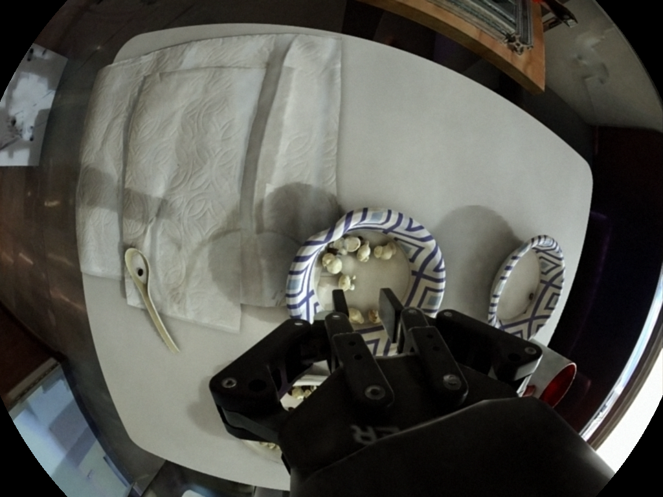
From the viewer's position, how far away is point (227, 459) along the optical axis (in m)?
0.31

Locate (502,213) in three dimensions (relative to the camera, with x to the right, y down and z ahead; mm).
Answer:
(204, -42, 249)

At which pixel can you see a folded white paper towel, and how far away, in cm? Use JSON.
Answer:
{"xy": [171, 191], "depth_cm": 21.7}

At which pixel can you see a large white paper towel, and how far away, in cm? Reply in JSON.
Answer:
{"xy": [294, 153], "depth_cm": 22.0}

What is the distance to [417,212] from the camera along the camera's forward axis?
24.3 centimetres

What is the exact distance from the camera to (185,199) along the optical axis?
221mm

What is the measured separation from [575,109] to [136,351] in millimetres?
1279

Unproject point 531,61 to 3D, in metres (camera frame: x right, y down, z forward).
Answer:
(0.310, -0.289, 0.219)

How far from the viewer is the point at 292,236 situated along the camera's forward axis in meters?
0.24

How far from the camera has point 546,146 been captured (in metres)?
0.23

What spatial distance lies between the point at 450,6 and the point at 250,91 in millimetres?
290

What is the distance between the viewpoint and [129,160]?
20.2 cm

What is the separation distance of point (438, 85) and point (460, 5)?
159mm

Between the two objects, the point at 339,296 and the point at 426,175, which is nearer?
the point at 339,296

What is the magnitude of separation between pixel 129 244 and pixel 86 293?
14.5cm

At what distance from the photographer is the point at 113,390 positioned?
0.894 ft

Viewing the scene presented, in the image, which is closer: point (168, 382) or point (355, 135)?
point (355, 135)

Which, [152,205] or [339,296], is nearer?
[339,296]

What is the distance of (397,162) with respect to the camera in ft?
0.76

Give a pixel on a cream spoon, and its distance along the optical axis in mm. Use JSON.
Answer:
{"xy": [147, 300], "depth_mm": 231}
